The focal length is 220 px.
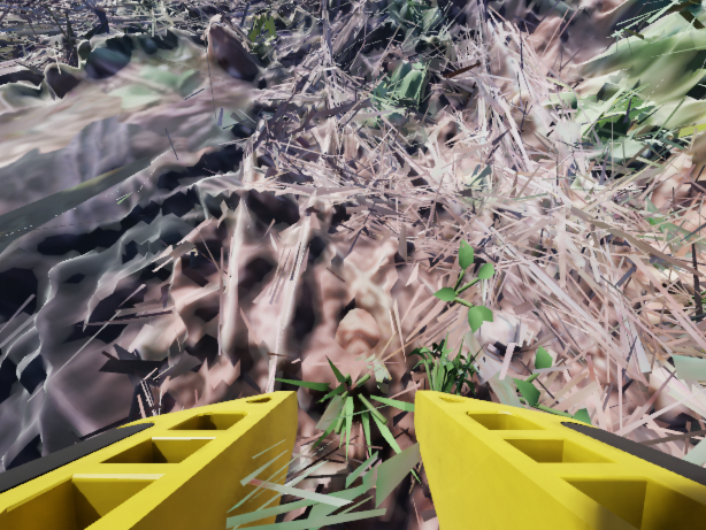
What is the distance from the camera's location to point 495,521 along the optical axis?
0.033m

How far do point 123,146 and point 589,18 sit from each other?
0.441 m

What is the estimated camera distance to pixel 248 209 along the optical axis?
126 millimetres

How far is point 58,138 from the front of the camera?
0.149 m

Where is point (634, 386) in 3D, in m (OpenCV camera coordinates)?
(0.141, 0.061, 0.109)

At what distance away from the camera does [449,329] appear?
0.118 metres

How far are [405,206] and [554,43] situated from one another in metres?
0.254

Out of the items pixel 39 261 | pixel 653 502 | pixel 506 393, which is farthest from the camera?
pixel 39 261

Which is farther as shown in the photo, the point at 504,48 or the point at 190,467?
the point at 504,48

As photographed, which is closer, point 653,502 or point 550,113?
point 653,502

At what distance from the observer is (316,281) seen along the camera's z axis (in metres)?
0.113

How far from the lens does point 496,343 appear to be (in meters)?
0.111

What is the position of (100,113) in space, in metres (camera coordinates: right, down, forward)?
(-0.182, -0.109, 0.164)

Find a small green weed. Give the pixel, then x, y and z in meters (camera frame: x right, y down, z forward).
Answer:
(443, 293), at (0.038, 0.012, 0.093)

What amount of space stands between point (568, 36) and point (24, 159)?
46.2 centimetres

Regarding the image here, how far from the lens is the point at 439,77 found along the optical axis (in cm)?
20.2

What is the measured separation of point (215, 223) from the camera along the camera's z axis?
12.5cm

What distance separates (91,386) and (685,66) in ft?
1.284
